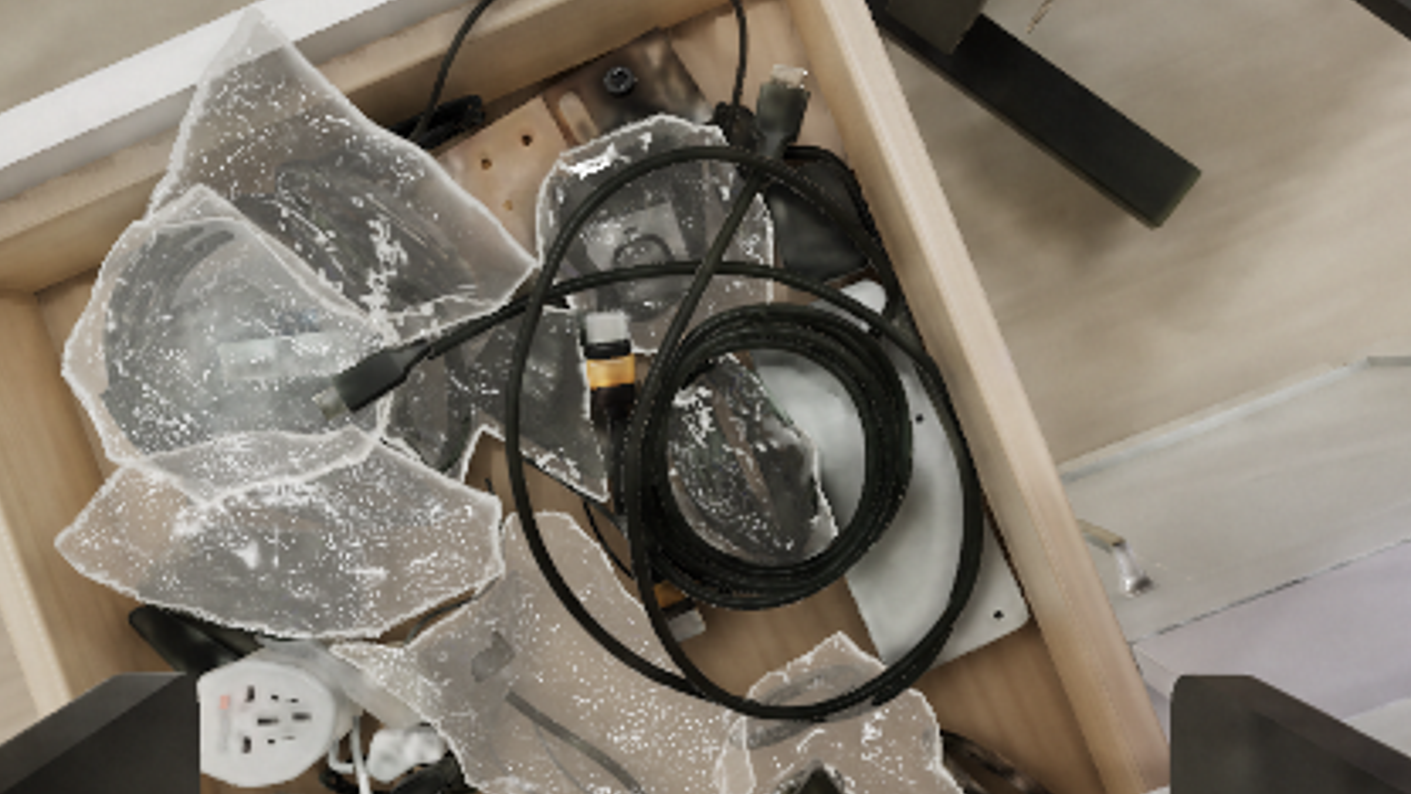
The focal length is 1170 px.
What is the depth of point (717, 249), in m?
0.480
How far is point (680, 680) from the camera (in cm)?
50.6
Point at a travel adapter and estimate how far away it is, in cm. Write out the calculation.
Location: (276, 704)
Endpoints: (277, 651), (283, 780)
Span in pixels = √((283 − 277)² + (780 − 651)²) = 129 px
Physical span ≈ 5.5 cm
Distance from the camera = focal length × physical span ÷ span in pixels = 1170 × 5.5 ÷ 129 = 49.9 cm
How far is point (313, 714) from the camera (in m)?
0.507
